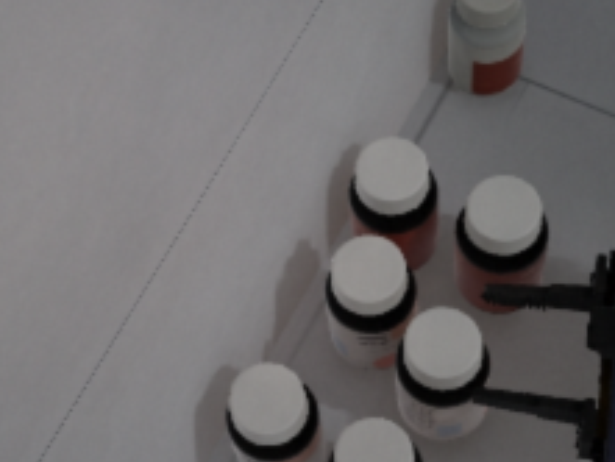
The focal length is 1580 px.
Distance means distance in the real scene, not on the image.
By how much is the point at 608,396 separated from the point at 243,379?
0.215 m

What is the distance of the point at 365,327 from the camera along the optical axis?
100.6cm

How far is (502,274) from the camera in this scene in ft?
3.355

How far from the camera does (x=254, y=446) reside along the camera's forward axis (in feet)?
3.199

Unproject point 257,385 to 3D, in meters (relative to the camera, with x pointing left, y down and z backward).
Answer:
(0.031, 0.094, -0.964)

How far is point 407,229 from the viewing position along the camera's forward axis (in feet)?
3.406

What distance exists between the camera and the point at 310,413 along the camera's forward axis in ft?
3.221

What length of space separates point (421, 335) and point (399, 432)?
0.207ft

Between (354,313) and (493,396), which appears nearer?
(493,396)

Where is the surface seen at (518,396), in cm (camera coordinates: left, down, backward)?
(-12.3, 9.7, -93.6)

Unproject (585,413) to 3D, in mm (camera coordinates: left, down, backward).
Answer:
(-158, 104, -917)

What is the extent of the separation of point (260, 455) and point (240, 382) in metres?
0.048

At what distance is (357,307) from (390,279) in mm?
27

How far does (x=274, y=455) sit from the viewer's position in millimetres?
975

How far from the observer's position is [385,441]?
37.11 inches

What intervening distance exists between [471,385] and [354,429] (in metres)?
0.084

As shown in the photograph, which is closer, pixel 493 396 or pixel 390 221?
pixel 493 396

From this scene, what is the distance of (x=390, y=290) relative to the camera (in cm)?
98.3

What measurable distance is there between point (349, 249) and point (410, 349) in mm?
77

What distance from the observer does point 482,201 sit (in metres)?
1.004
